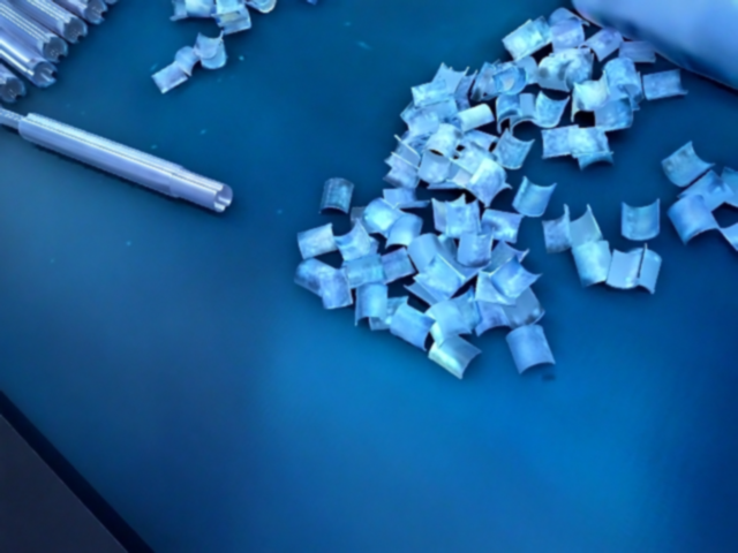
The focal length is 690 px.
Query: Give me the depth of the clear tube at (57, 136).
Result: That's 28.4 centimeters.
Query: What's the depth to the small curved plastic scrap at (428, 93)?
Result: Depth: 25.0 centimeters.
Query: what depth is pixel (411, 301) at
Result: 22.4 centimeters, roughly.
